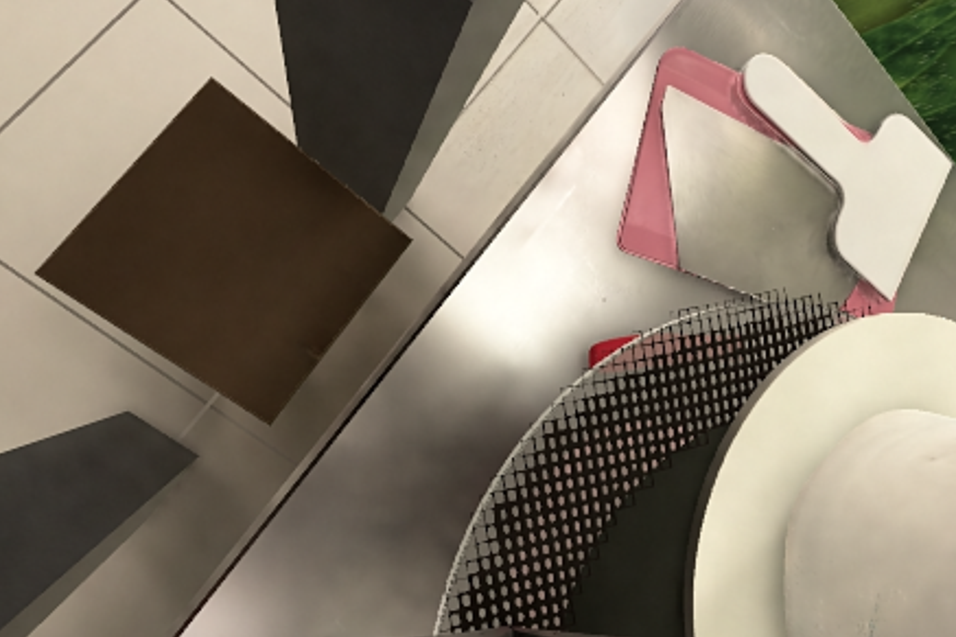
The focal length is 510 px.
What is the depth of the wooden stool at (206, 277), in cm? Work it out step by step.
Real span ≈ 25.6 cm
Edge pixels: (152, 349), (304, 152)
Span in the image = √((304 - 152)² + (349 - 152)²) = 249 px
Depth = focal length × real span / span in the image = 510 × 25.6 / 249 = 52.4 cm
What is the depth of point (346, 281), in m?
0.57
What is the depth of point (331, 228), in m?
0.56
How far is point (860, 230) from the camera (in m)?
0.33
